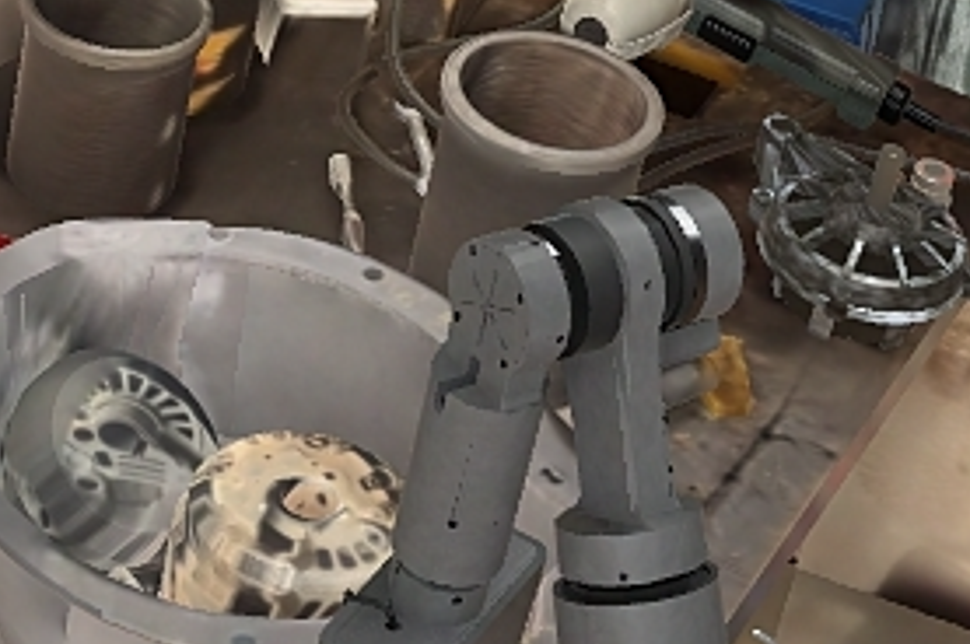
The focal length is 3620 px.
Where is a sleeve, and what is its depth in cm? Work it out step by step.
Position in the image: (127, 96)
Edge pixels: (18, 78), (192, 94)
Apparent span = sqrt((192 - 18)^2 + (94 - 78)^2) = 175 px
True span: about 10.0 cm
Depth = focal length * true span / apparent span = 3620 * 10.0 / 175 = 206.9 cm
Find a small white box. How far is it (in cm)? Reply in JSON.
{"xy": [327, 15], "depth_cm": 223.4}
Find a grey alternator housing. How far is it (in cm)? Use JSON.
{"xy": [849, 260], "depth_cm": 208.6}
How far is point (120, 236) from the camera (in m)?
1.783
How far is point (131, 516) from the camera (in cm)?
171.9
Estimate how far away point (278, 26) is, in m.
2.233
